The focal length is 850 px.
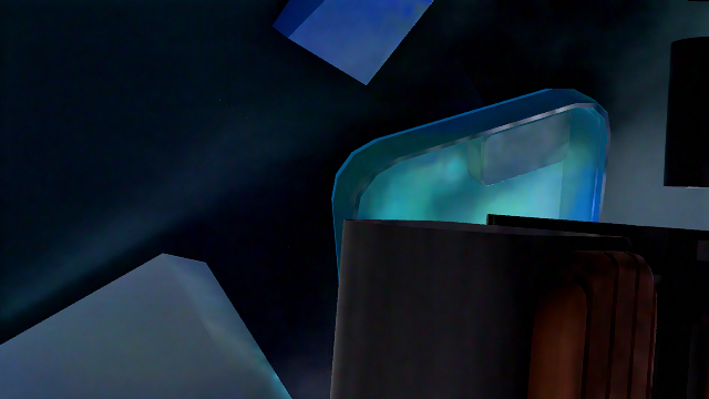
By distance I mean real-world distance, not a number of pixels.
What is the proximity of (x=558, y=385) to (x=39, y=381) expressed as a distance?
0.226 ft

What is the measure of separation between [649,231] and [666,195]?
0.324 ft

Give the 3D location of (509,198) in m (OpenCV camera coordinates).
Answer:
(0.025, 0.000, 0.136)

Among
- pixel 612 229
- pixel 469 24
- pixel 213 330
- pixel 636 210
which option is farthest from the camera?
pixel 636 210

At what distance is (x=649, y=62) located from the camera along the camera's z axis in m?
0.14

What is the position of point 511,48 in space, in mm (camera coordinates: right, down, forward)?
(23, -22, 124)

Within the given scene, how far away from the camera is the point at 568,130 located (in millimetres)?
129

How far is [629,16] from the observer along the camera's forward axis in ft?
0.43

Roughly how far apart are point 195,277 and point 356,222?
0.206 feet

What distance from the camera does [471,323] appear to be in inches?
1.68

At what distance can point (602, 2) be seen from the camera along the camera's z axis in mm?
128

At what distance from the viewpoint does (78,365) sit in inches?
3.74

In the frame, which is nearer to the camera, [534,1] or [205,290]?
[205,290]

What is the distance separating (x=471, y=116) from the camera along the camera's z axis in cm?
11.9

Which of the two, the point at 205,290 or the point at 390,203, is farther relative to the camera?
the point at 390,203

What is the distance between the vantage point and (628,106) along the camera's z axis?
0.14 metres

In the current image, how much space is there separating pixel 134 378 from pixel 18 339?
0.02 meters

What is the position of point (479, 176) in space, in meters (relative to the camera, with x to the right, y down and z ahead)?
(0.019, -0.003, 0.125)

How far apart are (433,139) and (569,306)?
70mm

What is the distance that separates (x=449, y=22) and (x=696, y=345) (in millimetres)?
66

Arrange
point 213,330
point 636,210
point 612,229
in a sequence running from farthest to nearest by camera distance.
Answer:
point 636,210
point 213,330
point 612,229

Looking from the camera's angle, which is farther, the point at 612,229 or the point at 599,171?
the point at 599,171

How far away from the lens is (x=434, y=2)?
11.5cm
